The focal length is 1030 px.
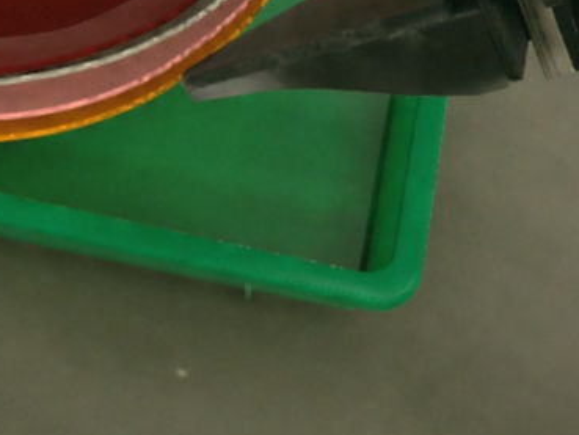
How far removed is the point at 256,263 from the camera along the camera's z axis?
0.383 m

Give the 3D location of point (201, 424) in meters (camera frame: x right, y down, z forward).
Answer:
(-0.036, 0.085, 0.424)

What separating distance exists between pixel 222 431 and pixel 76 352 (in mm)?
70

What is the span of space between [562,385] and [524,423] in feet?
0.078

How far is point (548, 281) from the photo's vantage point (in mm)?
458

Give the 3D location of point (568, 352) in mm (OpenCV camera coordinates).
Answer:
(120, 58, 447)

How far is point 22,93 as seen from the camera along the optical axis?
346mm

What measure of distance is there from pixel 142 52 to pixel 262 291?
0.423 feet

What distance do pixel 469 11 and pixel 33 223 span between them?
209 mm

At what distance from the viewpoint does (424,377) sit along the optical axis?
0.438 meters

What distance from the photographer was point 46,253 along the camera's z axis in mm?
445

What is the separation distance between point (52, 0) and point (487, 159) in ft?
0.680

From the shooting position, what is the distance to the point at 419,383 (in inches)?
17.21

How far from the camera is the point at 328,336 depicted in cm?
44.1

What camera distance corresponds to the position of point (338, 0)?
26.5 cm

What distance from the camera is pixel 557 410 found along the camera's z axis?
1.435 ft

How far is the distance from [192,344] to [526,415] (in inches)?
5.64

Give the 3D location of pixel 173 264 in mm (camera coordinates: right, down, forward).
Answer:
(-44, 18, 385)
